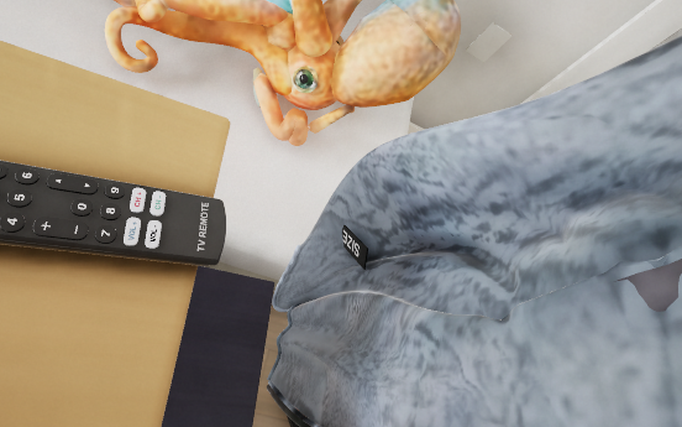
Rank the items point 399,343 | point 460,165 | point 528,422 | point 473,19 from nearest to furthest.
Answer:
point 528,422
point 399,343
point 460,165
point 473,19

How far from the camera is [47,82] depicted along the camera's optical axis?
0.234 meters

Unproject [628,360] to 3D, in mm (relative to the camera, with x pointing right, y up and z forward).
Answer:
(96, -49, 144)

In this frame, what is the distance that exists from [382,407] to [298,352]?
15.9 centimetres

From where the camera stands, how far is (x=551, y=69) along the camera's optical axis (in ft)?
4.258

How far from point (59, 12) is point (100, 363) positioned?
84.3cm

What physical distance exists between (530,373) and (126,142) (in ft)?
0.729

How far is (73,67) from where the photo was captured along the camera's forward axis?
24.3 cm

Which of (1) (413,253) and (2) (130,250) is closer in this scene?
(2) (130,250)

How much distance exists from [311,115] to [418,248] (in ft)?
2.178

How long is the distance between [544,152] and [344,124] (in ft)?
2.520

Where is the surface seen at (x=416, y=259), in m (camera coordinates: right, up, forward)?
(0.060, -0.036, 0.351)

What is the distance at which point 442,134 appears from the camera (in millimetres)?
327

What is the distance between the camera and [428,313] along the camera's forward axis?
0.835 feet

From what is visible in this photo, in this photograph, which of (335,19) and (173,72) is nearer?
(335,19)

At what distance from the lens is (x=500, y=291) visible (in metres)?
0.256

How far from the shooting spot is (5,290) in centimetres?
19.3

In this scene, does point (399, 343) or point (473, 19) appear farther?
point (473, 19)

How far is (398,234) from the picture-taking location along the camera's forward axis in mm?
390

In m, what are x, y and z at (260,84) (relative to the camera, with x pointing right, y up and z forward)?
(-0.152, 0.243, 0.862)

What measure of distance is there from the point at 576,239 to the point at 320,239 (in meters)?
0.288

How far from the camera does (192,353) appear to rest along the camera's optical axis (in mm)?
700

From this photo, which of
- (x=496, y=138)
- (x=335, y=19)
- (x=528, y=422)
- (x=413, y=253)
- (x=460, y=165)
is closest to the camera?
(x=528, y=422)
